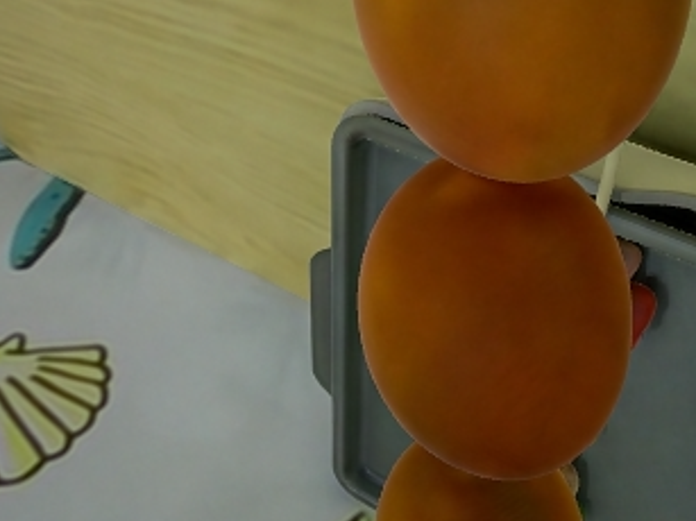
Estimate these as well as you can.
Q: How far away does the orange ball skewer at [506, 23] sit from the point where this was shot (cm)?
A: 5.5
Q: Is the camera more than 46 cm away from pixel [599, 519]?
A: no
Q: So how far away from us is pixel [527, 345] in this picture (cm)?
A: 7.1
